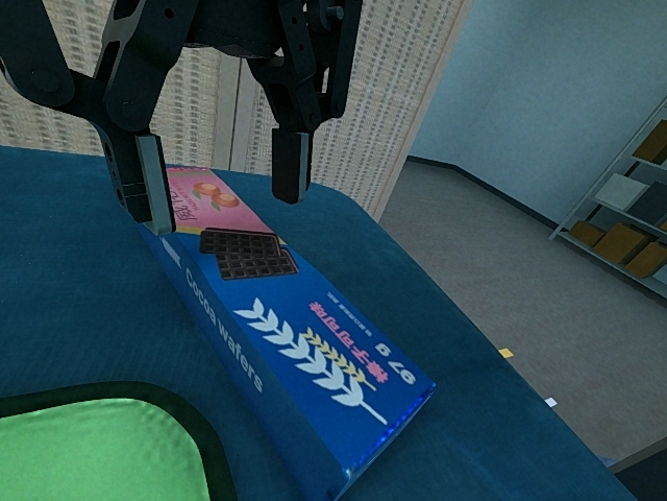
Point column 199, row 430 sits 12 cm from the camera.
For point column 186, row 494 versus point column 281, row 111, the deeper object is point column 281, row 111.
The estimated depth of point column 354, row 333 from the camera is 13 cm.
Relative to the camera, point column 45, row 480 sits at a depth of 9 cm.
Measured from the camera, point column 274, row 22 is 11 cm away.
